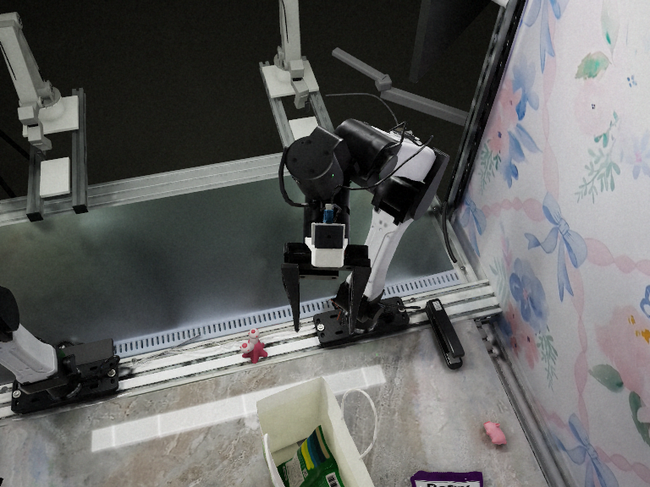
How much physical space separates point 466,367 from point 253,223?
1.978 feet

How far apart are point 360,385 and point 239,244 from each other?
44.8 centimetres

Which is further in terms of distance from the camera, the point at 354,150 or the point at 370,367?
the point at 370,367

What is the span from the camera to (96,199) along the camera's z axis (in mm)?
1466

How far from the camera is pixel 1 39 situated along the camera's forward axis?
1313mm

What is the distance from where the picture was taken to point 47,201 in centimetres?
145.8

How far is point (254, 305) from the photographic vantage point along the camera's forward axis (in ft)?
4.224

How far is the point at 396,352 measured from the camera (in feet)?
4.026

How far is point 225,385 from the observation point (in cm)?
117.8

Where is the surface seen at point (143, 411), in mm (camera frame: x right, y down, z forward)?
(-358, 332, 1144)

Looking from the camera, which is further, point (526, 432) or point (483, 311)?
point (483, 311)

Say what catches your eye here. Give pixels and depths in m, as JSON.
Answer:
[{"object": "paper bag", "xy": [279, 440], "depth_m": 1.062}, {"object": "red toy", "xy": [256, 348], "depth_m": 1.200}, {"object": "small pink toy", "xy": [495, 438], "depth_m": 1.096}, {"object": "black stapler", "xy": [451, 348], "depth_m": 1.185}]

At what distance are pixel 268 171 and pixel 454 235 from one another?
1.675 feet

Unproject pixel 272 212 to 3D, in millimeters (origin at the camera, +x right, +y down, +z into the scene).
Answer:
(-130, -77, 1447)

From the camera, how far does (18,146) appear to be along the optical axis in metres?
2.180

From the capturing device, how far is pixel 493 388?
1184 mm

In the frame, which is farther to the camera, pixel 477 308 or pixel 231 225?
pixel 231 225

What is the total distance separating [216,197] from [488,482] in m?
0.900
